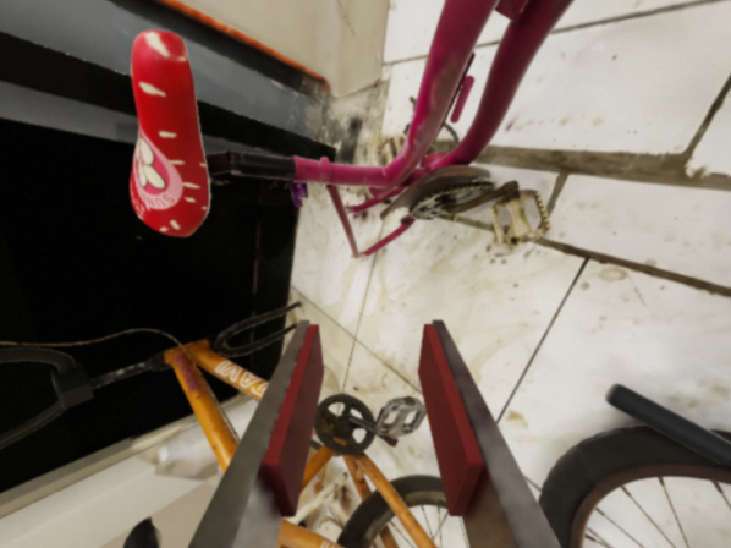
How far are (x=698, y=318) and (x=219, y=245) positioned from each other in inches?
38.87

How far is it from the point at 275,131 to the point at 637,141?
0.65m

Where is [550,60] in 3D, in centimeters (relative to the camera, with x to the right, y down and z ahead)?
(27.9, -31.9, 36.6)

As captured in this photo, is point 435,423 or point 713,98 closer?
point 435,423

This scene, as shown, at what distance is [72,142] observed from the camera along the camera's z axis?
50.0 cm

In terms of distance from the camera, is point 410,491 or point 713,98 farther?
point 410,491

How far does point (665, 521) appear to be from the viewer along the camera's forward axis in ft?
1.09

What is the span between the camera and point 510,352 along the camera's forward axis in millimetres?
450

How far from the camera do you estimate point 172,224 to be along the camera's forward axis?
0.918 feet

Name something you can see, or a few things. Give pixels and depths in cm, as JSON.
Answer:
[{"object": "orange bicycle", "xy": [340, 436], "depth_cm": 50.9}, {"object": "handlebar", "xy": [671, 426], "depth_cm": 27.4}]

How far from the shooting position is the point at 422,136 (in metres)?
0.29

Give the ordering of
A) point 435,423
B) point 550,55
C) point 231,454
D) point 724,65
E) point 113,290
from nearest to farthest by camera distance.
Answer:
point 435,423
point 724,65
point 550,55
point 231,454
point 113,290

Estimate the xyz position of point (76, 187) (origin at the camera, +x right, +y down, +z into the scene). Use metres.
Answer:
(-0.602, -0.180, 0.526)

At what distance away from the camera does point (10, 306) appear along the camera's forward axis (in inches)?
20.75

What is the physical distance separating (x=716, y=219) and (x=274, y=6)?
0.92 metres

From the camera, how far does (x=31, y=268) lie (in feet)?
1.73

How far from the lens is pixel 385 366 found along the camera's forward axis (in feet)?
2.22

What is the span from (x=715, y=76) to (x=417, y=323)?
53.6cm
